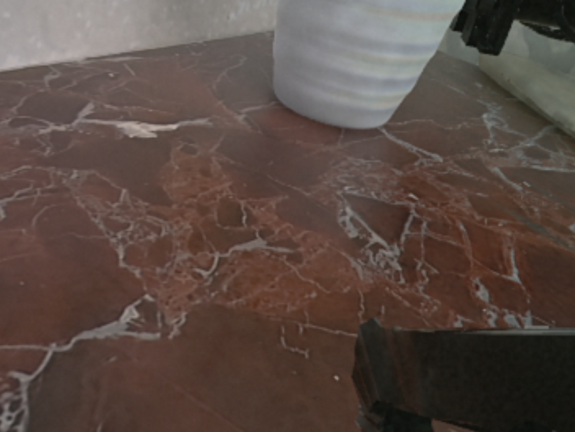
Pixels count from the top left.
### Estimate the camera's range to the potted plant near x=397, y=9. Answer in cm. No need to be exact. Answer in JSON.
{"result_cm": 36}

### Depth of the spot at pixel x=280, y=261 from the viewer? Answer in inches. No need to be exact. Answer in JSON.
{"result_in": 11}

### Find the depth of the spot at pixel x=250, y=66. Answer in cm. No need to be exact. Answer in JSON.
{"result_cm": 48}

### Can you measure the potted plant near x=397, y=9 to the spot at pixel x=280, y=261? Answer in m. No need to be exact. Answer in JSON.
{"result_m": 0.18}

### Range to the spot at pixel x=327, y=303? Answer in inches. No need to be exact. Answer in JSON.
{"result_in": 10}

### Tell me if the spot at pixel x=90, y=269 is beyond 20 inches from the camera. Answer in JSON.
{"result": false}

